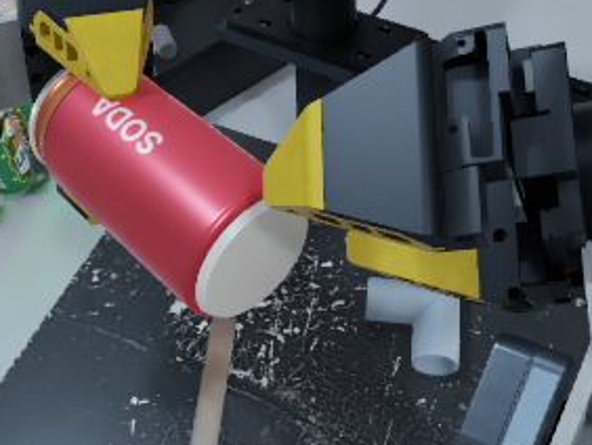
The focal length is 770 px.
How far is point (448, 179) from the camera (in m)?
0.222
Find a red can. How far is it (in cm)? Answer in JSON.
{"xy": [179, 221], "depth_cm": 30.6}
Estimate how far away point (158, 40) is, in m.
1.005
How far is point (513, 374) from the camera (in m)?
0.240
